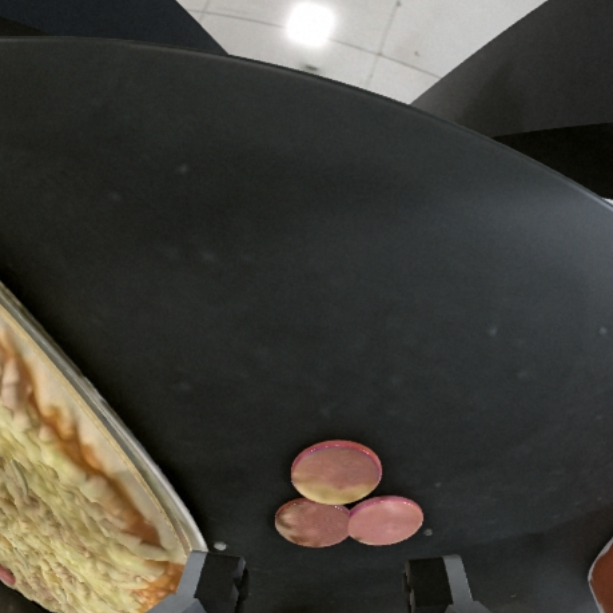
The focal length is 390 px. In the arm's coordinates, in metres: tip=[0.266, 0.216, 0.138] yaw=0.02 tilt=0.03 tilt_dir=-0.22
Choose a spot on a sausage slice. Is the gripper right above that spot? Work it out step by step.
Sausage slice: pixel (329, 478)
Spot straight below the gripper: (326, 464)
Gap right in the picture ≈ 0.001 m
Gap up in the picture ≈ -0.008 m
Picture right, in the arm's axes = (cos(yaw), sin(yaw)) = (cos(0.02), sin(0.02)) = (1.000, 0.020)
Picture up, in the arm's axes = (-sin(yaw), cos(yaw)) = (-0.020, 1.000)
Move = gap right × picture right + gap up × picture up = 0.001 × (1.000, 0.020) + (-0.008) × (-0.020, 1.000) = (0.001, -0.008) m
New position = tip + move = (0.266, 0.216) + (0.001, -0.008) = (0.267, 0.208) m
Length of the move = √(0.001² + (-0.008)²) = 0.008 m
Lined up (within 0.02 m)? 0.008 < 0.02, so yes
